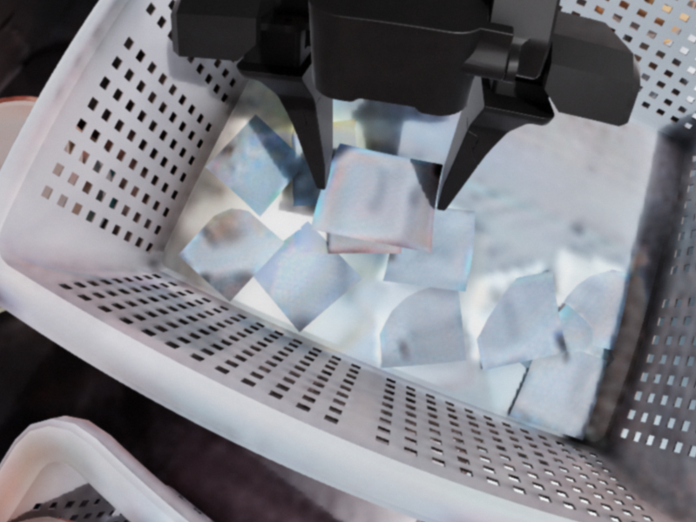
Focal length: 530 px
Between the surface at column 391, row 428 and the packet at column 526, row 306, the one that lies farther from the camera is the packet at column 526, row 306.
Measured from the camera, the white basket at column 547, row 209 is 32.0cm away.
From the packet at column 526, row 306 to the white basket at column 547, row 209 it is 6.4cm.
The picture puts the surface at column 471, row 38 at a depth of 12.2cm.
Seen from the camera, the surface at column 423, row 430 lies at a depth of 22.9cm.
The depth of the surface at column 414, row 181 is 26.4cm.
